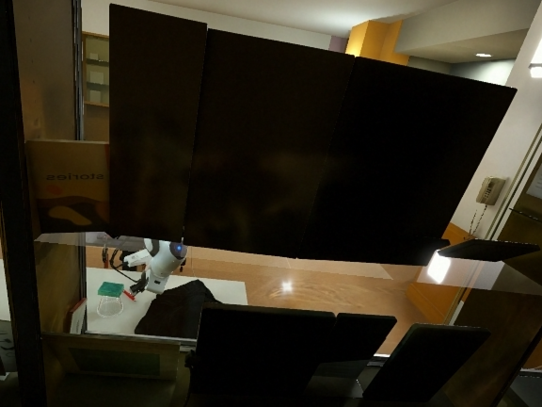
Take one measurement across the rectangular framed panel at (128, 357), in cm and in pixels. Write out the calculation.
Real size ≈ 29.1 cm
Endpoints: (52, 351), (177, 361)
Size in the image = √((177 - 52)² + (361 - 351)²) = 125 px
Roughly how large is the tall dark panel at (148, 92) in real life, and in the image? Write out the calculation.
Real size ≈ 39.4 cm
Endpoints: (131, 236), (158, 13)
Size in the image = √((158 - 131)² + (236 - 13)²) = 225 px
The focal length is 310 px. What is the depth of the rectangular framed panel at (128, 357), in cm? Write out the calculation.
Distance from the camera = focal length × real size / size in the image = 310 × 29.1 / 125 = 72.2 cm
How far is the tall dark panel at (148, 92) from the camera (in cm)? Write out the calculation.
Distance from the camera = focal length × real size / size in the image = 310 × 39.4 / 225 = 54.3 cm
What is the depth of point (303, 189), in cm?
59.1
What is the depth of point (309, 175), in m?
0.579
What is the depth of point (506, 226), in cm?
82.6
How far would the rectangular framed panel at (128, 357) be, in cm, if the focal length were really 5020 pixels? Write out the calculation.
Distance from the camera = focal length × real size / size in the image = 5020 × 29.1 / 125 = 1168.7 cm
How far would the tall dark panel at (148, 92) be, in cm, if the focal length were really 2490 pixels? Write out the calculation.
Distance from the camera = focal length × real size / size in the image = 2490 × 39.4 / 225 = 436.0 cm
